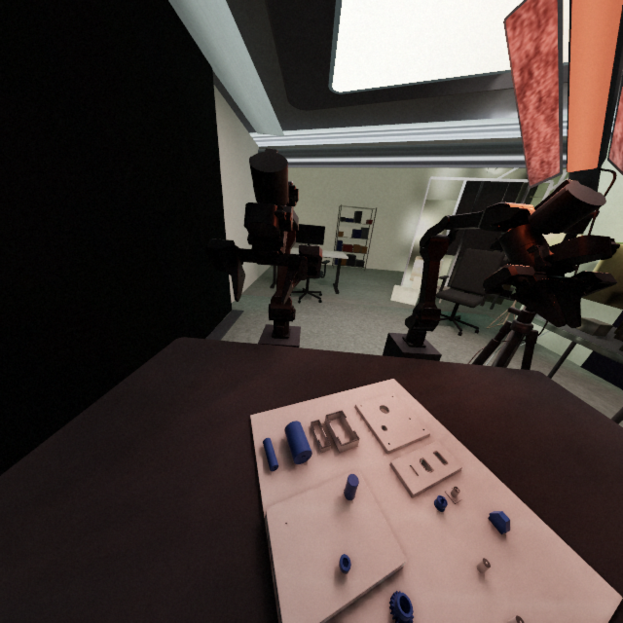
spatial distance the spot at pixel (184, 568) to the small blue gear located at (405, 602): 250 millimetres
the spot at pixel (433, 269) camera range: 678 millimetres
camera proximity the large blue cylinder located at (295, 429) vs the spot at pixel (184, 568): The spot at pixel (184, 568)
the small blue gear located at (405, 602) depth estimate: 216 millimetres
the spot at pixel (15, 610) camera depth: 204 millimetres
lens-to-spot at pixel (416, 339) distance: 727 millimetres
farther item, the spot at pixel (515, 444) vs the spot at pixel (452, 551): The spot at pixel (515, 444)
